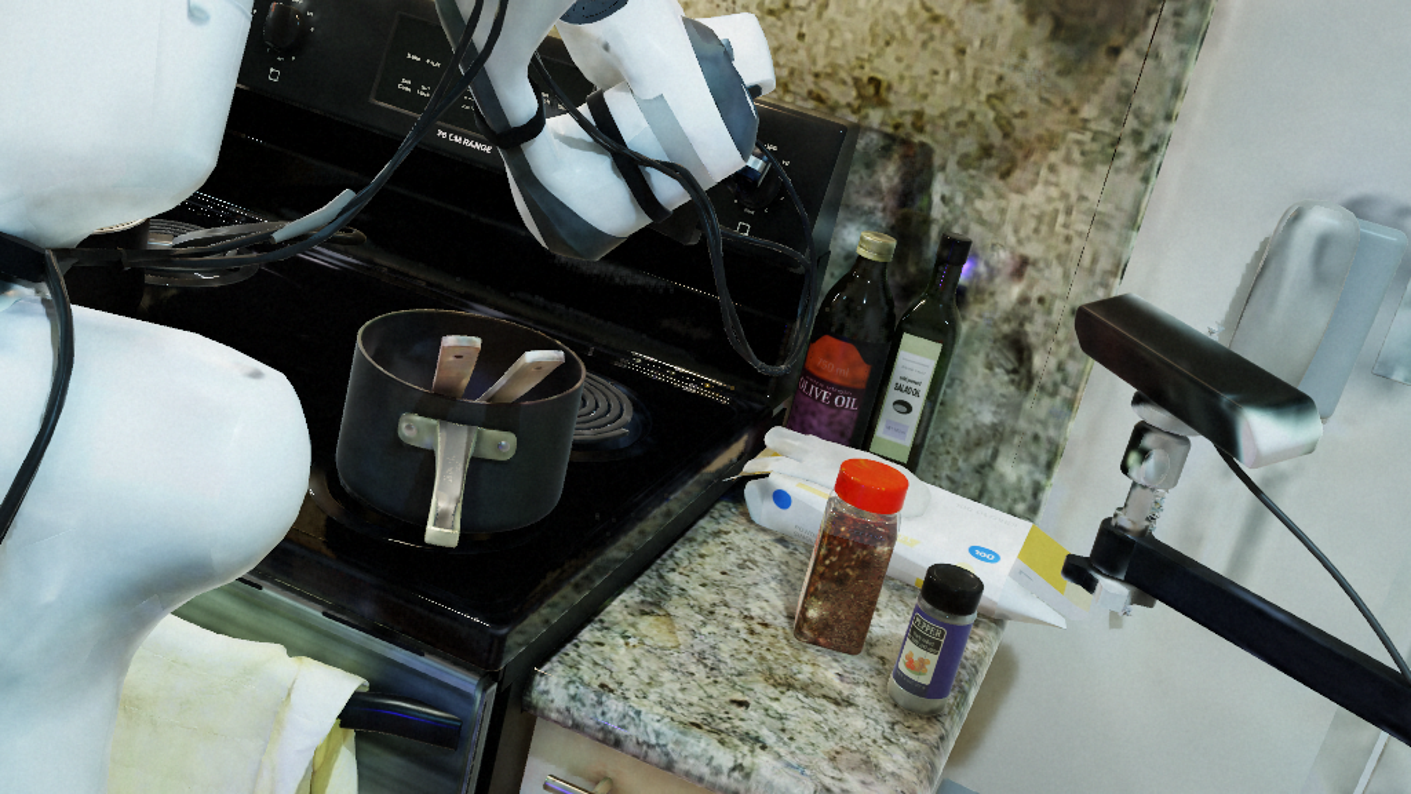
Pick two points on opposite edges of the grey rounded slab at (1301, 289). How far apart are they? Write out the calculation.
True size ≈ 7.3 cm
Endpoints: (1256, 271), (1336, 303)
Apparent size = √((1336 - 1256)² + (303 - 271)²) = 86 px
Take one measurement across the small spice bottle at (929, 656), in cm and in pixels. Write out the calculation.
True size ≈ 4.5 cm
Endpoints: (901, 647), (958, 666)
Apparent size = √((958 - 901)² + (666 - 647)²) = 60 px
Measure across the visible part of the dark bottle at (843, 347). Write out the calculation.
True size ≈ 7.6 cm
Endpoints: (810, 339), (885, 359)
Apparent size = √((885 - 810)² + (359 - 339)²) = 78 px
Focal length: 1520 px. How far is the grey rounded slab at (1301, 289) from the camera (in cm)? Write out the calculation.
Distance from the camera = focal length × true size / apparent size = 1520 × 7.3 / 86 = 129.0 cm
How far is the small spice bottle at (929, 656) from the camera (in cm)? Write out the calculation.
Distance from the camera = focal length × true size / apparent size = 1520 × 4.5 / 60 = 114.0 cm
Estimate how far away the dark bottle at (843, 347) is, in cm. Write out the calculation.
Distance from the camera = focal length × true size / apparent size = 1520 × 7.6 / 78 = 148.1 cm
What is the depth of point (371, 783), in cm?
108.5
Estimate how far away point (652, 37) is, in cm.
103.3
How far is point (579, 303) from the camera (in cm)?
158.2
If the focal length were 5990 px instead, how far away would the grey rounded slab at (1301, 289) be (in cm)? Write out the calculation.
Distance from the camera = focal length × true size / apparent size = 5990 × 7.3 / 86 = 508.5 cm
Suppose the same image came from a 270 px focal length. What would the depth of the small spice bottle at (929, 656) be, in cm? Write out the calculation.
Distance from the camera = focal length × true size / apparent size = 270 × 4.5 / 60 = 20.2 cm
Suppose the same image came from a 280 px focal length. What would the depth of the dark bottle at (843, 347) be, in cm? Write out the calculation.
Distance from the camera = focal length × true size / apparent size = 280 × 7.6 / 78 = 27.3 cm
